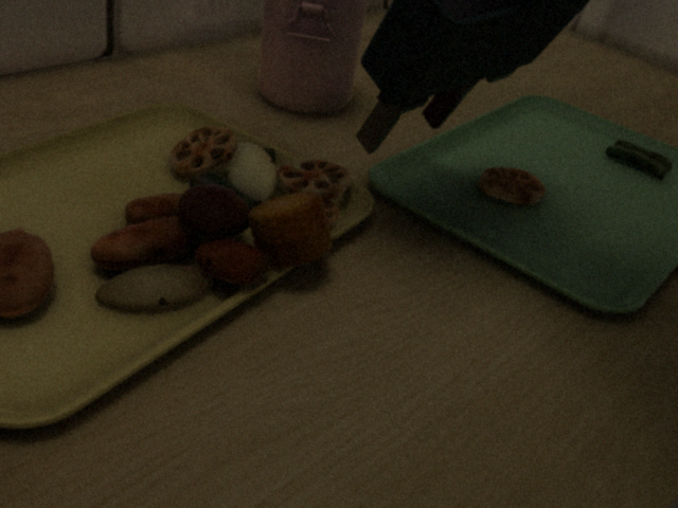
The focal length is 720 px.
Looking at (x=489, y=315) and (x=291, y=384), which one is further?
(x=489, y=315)

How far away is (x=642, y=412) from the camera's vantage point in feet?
1.313

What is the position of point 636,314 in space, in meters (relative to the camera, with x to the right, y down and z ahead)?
(0.197, 0.040, 0.474)

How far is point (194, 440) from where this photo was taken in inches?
13.41

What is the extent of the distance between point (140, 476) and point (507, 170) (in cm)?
39.4

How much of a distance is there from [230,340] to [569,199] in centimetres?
32.5

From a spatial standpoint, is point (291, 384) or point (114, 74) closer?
point (291, 384)

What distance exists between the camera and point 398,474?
34.2 cm

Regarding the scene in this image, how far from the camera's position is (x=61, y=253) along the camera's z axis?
17.15 inches

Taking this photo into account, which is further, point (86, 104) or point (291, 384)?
point (86, 104)

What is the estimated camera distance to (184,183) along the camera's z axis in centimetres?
52.1

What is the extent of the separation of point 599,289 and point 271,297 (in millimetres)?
224

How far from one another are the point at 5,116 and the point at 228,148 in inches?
7.50

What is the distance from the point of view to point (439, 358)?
41.2cm

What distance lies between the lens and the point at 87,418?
0.342 m

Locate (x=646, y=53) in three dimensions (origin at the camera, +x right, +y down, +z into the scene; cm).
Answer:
(39.9, -26.0, 92.9)

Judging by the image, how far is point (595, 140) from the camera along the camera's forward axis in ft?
2.271

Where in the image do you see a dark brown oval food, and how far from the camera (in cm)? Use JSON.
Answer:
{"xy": [198, 201], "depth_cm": 43.5}

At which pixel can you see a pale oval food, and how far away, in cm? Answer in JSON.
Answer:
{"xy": [148, 290], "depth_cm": 40.3}
